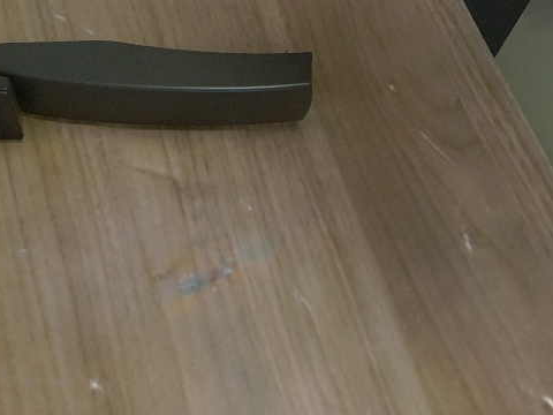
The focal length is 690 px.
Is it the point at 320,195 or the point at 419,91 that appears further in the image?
the point at 419,91

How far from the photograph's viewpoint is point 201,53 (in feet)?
1.05

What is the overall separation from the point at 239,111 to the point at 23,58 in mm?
100

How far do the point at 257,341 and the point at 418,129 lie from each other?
0.460 ft

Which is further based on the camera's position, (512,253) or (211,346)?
(512,253)

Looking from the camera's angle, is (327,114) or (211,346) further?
(327,114)

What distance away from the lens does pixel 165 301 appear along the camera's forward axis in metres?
0.30

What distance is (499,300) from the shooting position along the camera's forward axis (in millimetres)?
318

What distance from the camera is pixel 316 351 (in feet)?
0.97

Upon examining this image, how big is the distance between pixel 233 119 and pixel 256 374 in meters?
0.12

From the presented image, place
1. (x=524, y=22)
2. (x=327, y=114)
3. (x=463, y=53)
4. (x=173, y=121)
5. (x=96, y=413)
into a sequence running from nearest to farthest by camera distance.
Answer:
(x=96, y=413) → (x=173, y=121) → (x=327, y=114) → (x=463, y=53) → (x=524, y=22)

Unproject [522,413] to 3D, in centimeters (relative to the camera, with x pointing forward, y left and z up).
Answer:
(29.5, -10.3, -8.6)

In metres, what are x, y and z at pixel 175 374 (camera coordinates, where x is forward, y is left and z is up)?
(0.284, 0.041, -0.069)

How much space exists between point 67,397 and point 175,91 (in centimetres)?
13.8

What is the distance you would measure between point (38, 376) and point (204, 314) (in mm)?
72

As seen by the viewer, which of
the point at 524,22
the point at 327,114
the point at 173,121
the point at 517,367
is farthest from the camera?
the point at 524,22

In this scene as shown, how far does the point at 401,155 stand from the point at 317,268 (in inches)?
3.03

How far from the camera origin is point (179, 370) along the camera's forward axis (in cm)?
28.4

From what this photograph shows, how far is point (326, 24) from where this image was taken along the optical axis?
15.03 inches

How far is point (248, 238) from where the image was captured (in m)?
0.32

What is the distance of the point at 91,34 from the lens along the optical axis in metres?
0.36

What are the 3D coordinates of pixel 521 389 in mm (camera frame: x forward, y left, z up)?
(300, -104, -77)

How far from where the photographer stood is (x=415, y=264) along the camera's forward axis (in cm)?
32.1
